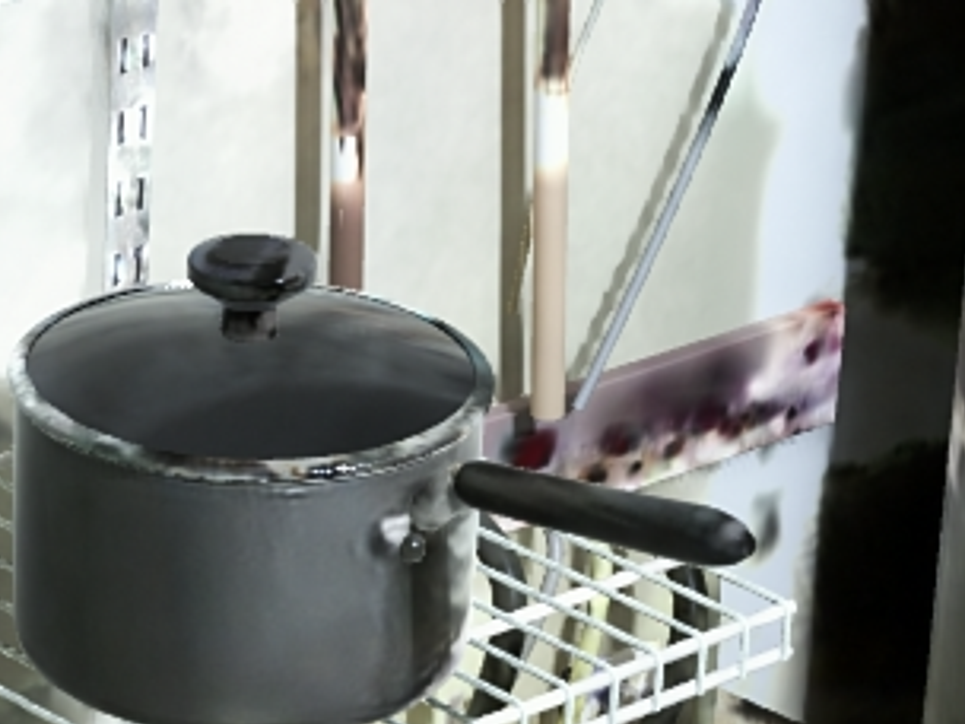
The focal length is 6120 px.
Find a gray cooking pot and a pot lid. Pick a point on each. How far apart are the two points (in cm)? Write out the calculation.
Gray cooking pot: at (166, 614), depth ~ 233.5 cm
Pot lid: at (246, 385), depth ~ 233.9 cm
Gap in the image plane ~ 9.2 cm
Depth gap = 233.9 - 233.5 = 0.4 cm
Total distance = sqrt(gap in the image plane**2 + depth gap**2) = sqrt(9.2**2 + 0.4**2) = 9.2 cm
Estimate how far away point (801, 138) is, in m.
2.91
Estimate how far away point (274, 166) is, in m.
2.67
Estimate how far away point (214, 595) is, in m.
2.33
